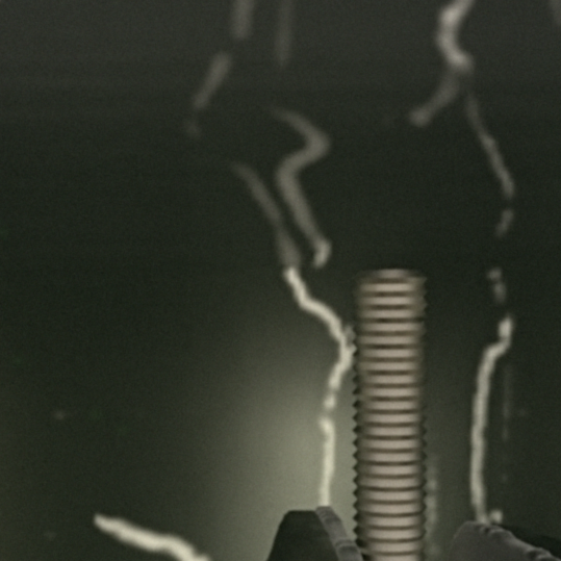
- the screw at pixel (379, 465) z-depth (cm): 9
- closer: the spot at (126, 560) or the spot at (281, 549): spot at (281, 549)
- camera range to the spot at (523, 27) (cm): 13
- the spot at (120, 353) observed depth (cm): 13
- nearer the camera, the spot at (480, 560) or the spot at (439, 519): spot at (480, 560)
